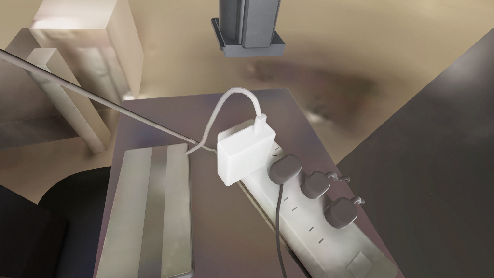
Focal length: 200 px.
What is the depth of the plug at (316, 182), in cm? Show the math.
Real size ~ 3.1 cm
Edges: (304, 195), (325, 174)
Apparent size = sqrt((325 - 304)**2 + (195 - 174)**2) = 30 px
Distance from the camera = focal length * real size / apparent size = 200 * 3.1 / 30 = 20.7 cm
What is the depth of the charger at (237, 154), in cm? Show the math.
Real size ~ 6.8 cm
Edges: (217, 168), (274, 131)
Apparent size = sqrt((274 - 217)**2 + (168 - 131)**2) = 68 px
Distance from the camera = focal length * real size / apparent size = 200 * 6.8 / 68 = 20.0 cm
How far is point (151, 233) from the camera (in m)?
0.18
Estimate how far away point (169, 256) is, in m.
0.17
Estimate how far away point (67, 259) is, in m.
0.50
